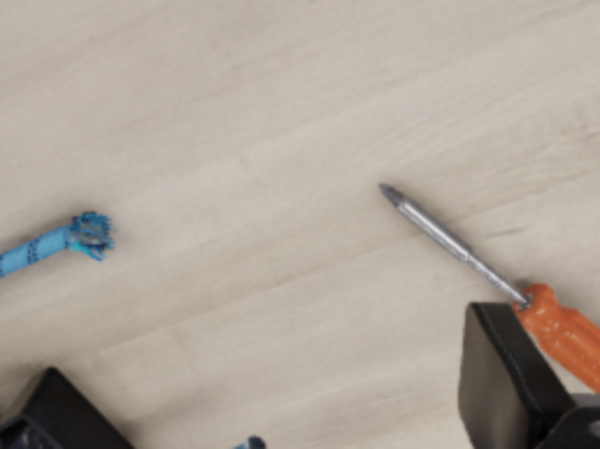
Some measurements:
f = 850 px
the point at [245, 17] distance from lens (inches): 16.4
estimated depth of the point at [554, 392] (inches): 4.6
camera range to the point at [29, 91] (inches): 17.2
additional distance the point at [340, 387] beyond the point at [124, 75] (inches): 3.6
the point at [196, 87] depth (from camera) (inches): 17.1
lens-to-point at [77, 96] distance (inches): 17.3
distance from the point at [245, 17] to the point at [77, 96] (inches): 3.8
